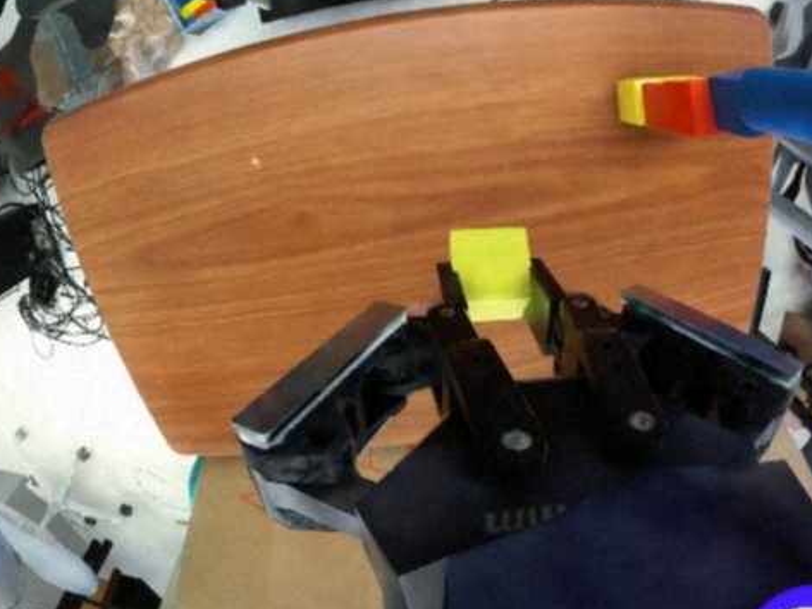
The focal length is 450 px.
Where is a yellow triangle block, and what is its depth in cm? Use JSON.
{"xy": [482, 269], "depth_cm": 16.1}
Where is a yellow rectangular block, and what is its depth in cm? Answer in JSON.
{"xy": [625, 100], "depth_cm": 26.2}
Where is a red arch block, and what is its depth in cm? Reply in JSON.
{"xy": [688, 102], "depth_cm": 19.4}
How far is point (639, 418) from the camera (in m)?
0.074
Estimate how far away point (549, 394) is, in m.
0.095
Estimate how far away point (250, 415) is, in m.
0.082
